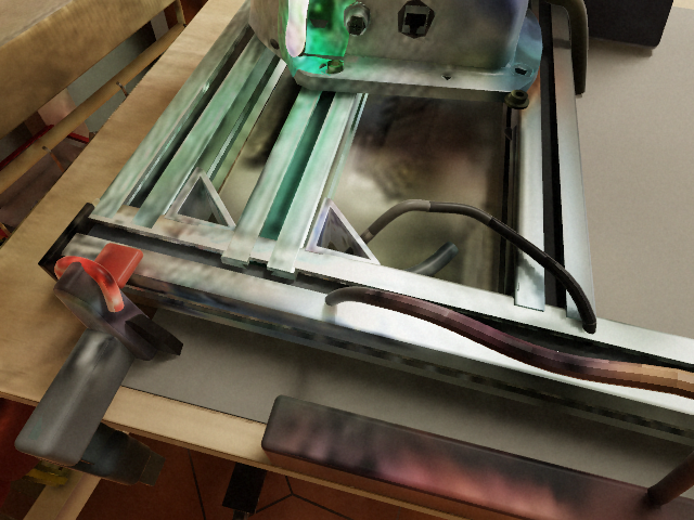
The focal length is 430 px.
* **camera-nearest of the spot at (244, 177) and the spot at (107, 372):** The spot at (107, 372)
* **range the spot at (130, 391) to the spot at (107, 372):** 21mm
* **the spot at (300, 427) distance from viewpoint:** 167mm
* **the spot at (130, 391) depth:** 213mm
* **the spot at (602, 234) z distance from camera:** 280mm
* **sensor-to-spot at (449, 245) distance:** 243mm
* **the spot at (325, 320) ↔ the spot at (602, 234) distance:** 198mm
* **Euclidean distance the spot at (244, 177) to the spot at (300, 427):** 183mm
